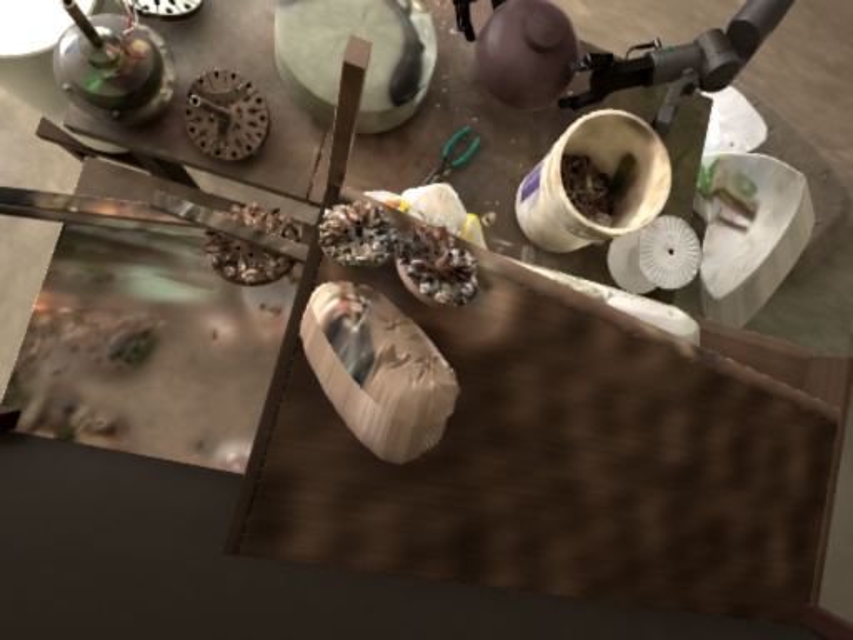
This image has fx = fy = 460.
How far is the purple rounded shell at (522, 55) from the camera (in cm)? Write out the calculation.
Physical size ≈ 17.9 cm
Opposite edges: (475, 55), (579, 55)
Apparent size = 579 - 475 = 104 px
Distance = focal length * physical size / apparent size = 460 * 17.9 / 104 = 79.2 cm
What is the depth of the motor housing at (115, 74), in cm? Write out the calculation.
Physical size ≈ 15.0 cm
Opposite edges: (115, 15), (115, 122)
Apparent size = 122 - 15 = 107 px
Distance = focal length * physical size / apparent size = 460 * 15.0 / 107 = 64.5 cm
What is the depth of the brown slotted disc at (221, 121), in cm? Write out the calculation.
Physical size ≈ 13.4 cm
Opposite edges: (198, 145), (256, 86)
Apparent size = sqrt((256 - 198)^2 + (145 - 86)^2) = 83 px
Distance = focal length * physical size / apparent size = 460 * 13.4 / 83 = 74.3 cm
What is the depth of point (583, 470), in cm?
70.7
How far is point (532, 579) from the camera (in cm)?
67.7
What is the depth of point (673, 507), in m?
0.751
